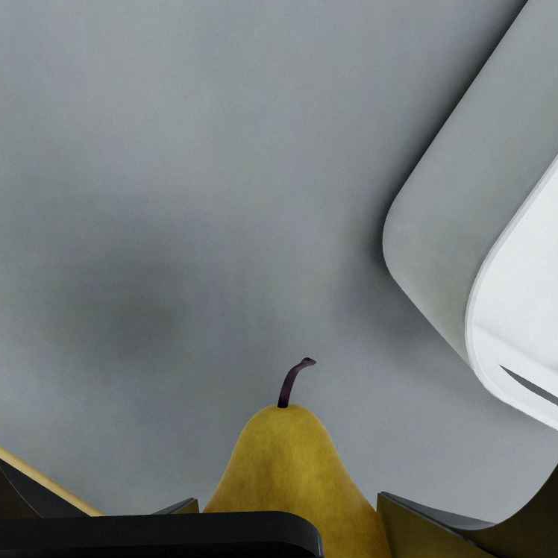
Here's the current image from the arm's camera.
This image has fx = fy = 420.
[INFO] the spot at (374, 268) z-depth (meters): 0.218
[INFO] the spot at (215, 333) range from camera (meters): 0.214
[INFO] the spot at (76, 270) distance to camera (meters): 0.189
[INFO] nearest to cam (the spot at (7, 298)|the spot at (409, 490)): spot at (7, 298)
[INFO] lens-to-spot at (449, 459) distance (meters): 0.282
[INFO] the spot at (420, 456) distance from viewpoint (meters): 0.276
